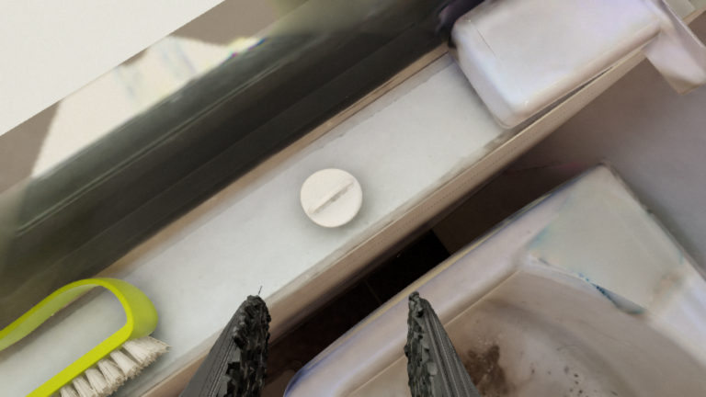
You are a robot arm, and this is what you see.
From the viewpoint of this photo, the green scrubbing brush seen at (85, 373) is 17.8 cm away.
From the viewpoint of this photo, the point at (9, 338) is 18.3 cm away.
Between the green scrubbing brush seen at (85, 373) and the white sink plug seen at (332, 198), the distance is 12.0 cm.
Along the camera's viewing axis, the white sink plug seen at (332, 198) is 19.0 cm out.
The distance between the lens and the point at (498, 333) is 63.0 cm.
Seen from the camera, the point at (583, 370) lies at a depth of 61.1 cm.
The point at (625, 303) is at a depth of 40.7 cm.
The depth at the point at (525, 3) is 19.9 cm.
